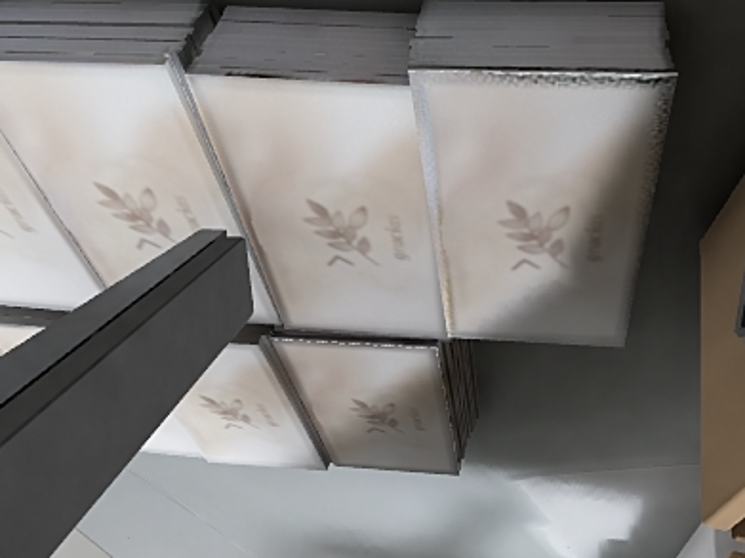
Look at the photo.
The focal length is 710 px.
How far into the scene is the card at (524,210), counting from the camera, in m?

0.165

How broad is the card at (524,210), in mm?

51

